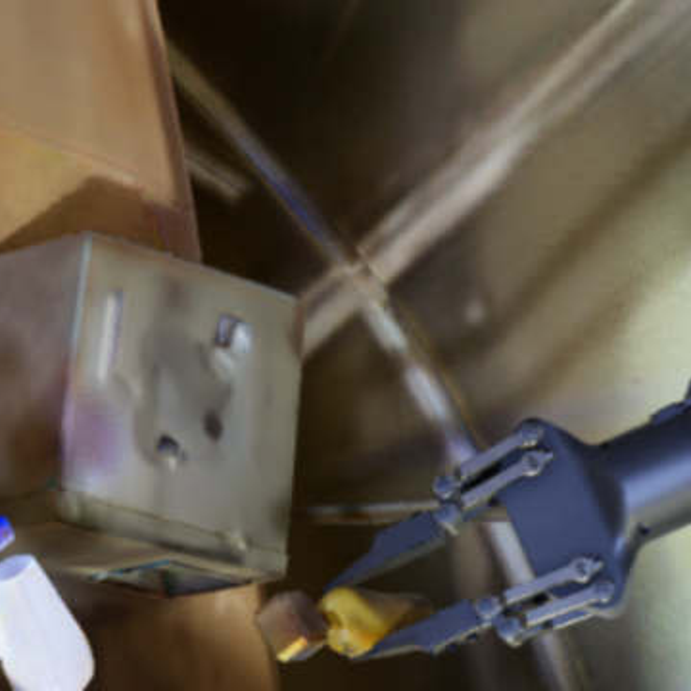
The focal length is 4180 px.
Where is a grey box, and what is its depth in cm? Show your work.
Location: (190, 363)
Edges: (107, 585), (145, 246)
Span in pixels = √((145 - 107)² + (585 - 246)²) = 341 px
True span ≈ 17.2 cm
Depth = focal length × true span / span in pixels = 4180 × 17.2 / 341 = 210.8 cm
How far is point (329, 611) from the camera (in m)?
1.824
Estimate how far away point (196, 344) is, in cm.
202.7
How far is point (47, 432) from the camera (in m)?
1.968
